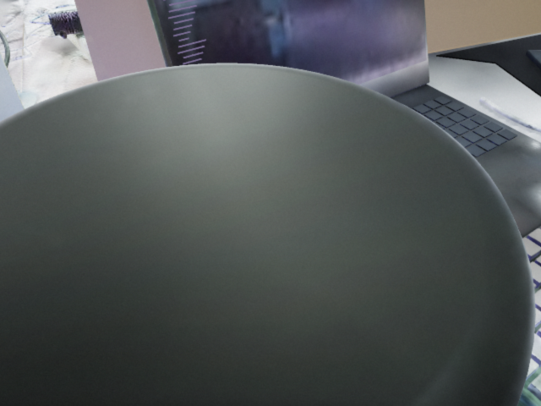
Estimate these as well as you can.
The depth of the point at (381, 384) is 0.03m.
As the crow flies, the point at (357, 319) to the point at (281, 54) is 0.46m.
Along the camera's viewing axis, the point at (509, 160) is 0.46m out.
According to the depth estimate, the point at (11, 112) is 0.48m from the camera.
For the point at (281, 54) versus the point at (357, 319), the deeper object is the point at (281, 54).
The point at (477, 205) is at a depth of 0.04m.
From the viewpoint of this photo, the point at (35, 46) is 0.76m away.
